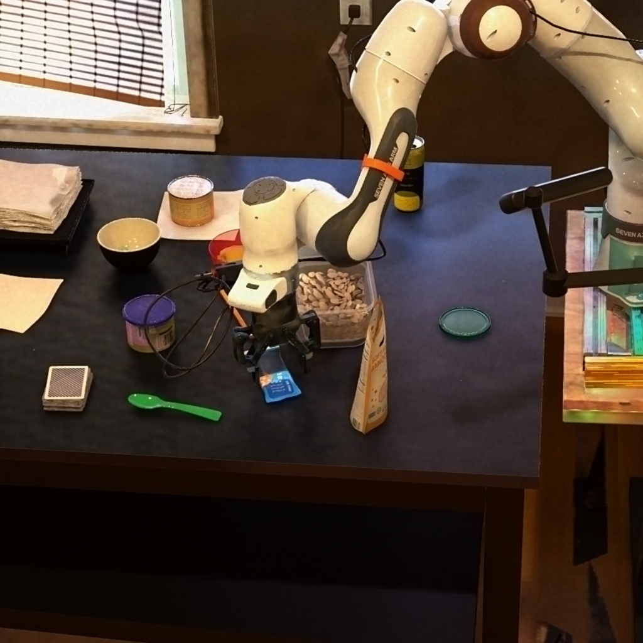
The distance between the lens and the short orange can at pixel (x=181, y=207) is 3.4 m.
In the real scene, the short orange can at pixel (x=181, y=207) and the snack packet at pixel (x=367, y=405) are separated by 0.7 m, point to point.
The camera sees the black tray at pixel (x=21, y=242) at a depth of 3.3 m.
